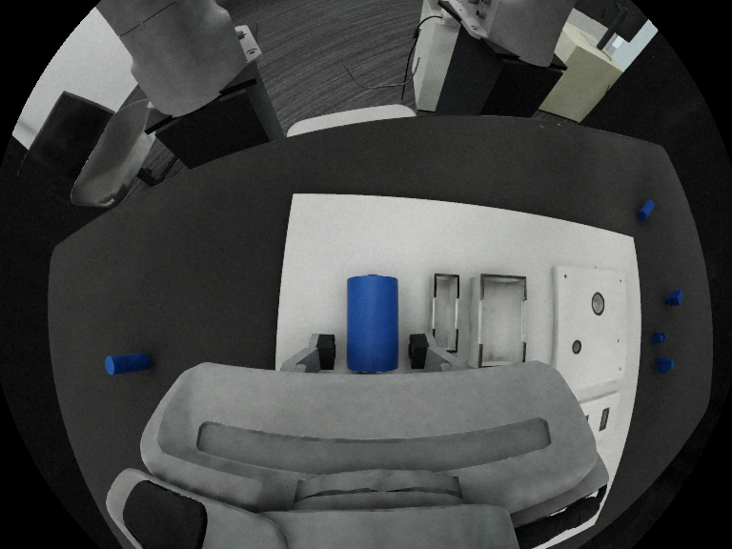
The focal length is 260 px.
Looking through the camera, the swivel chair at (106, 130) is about 61.1 cm away.
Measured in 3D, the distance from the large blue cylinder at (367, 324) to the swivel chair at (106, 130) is 139.1 cm.
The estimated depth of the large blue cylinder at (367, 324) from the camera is 15.1 cm.
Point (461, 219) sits 19.8 cm from the camera.
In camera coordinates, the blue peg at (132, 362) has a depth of 15.6 cm.
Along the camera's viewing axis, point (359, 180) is 21.3 cm out.
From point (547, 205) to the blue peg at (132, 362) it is 41.4 cm.
